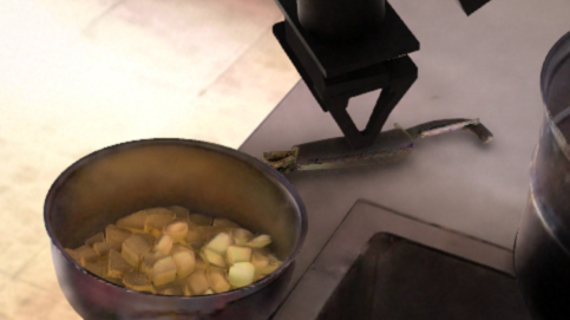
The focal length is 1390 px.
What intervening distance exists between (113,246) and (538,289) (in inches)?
10.21

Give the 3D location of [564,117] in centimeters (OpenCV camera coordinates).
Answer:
(18.2, -2.8, 90.5)

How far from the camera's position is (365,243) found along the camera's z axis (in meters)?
0.92

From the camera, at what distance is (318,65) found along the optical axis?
88.5 centimetres

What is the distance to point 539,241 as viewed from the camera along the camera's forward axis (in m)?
0.82

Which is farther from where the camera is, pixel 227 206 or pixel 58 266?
pixel 227 206

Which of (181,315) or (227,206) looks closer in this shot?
(181,315)

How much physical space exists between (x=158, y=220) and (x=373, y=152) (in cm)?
18.7

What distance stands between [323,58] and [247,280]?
152 mm

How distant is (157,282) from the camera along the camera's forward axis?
826 millimetres

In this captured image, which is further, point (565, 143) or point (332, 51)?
point (332, 51)

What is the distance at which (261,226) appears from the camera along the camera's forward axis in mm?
887

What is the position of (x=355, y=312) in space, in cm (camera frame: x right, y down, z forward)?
(4.8, 10.3, 93.9)

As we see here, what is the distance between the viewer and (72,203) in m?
0.86

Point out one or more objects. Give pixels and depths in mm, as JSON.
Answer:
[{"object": "potato chunk", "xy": [166, 272], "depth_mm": 823}, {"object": "utensil", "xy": [338, 149], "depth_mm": 979}]

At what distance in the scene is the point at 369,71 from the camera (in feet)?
2.97

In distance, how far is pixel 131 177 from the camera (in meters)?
0.89

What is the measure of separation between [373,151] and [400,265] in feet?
0.30
